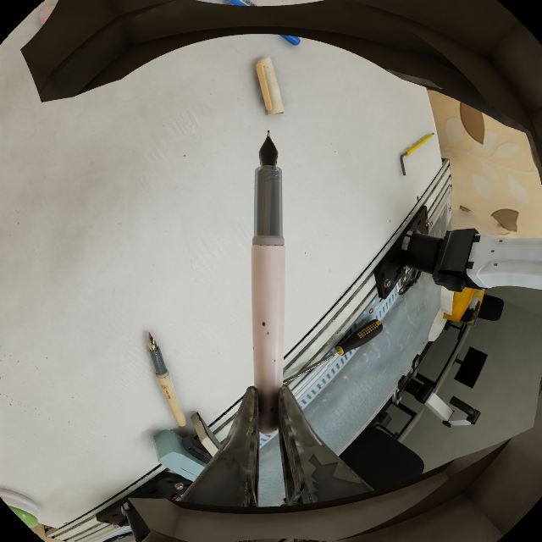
Is the beige pen at pixel 175,411 located on the left relative to the gripper in this image? Yes or no?
Yes

Determine the vertical component, in the gripper camera image, of the cream pen cap at pixel 267,83's offset from the gripper's pointing line. I need it in centimetres. Reply in plain English.
From the hand camera's perspective, the cream pen cap at pixel 267,83 is offset from the gripper centerline by 15.9 centimetres up.

Approach-axis distance from fingertips to the beige pen at pixel 175,411, please. I need it in centimetres. Reply in plain English.
Along where the gripper points, the separation between its tips and the beige pen at pixel 175,411 is 6.4 centimetres.

